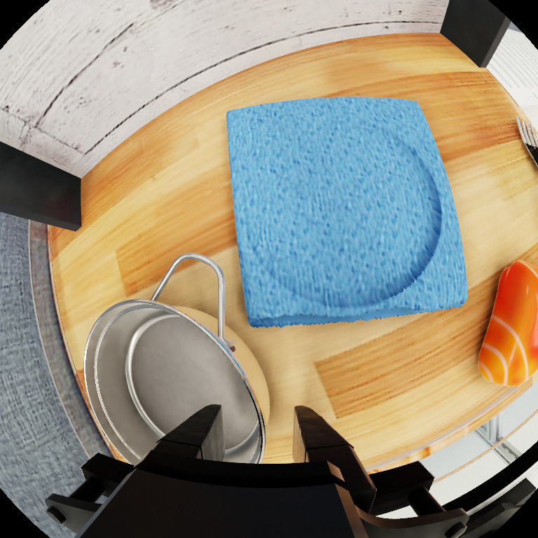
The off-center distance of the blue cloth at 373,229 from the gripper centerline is five centimetres to the right.
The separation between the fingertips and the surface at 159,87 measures twenty centimetres.
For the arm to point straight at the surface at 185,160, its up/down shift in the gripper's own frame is fourteen centimetres up.
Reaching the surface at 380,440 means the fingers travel six centimetres to the right, two centimetres down and one centimetre forward.
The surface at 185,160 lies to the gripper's left.
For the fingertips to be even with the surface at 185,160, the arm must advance three centimetres.
